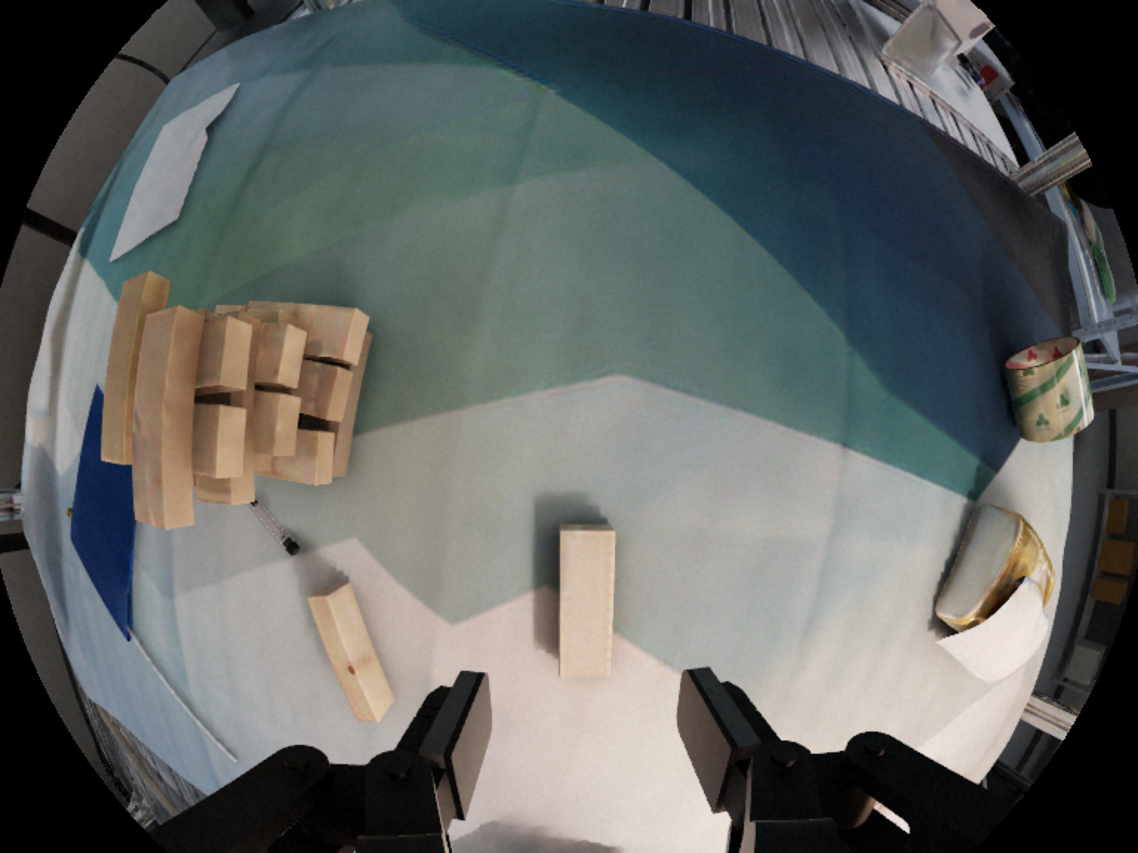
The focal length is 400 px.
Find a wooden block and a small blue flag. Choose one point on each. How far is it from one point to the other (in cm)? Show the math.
Wooden block: pixel (580, 656), depth: about 16.9 cm
Small blue flag: pixel (120, 493), depth: about 17.7 cm
Gap in the image plane: about 37.3 cm
Depth gap = 17.7 - 16.9 = 0.8 cm
Distance = sqrt(gap in the image plane^2 + depth gap^2) = sqrt(37.3^2 + 0.8^2) = 37.3 cm
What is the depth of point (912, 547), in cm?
19.1
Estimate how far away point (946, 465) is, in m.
0.194
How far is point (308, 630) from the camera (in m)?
0.181
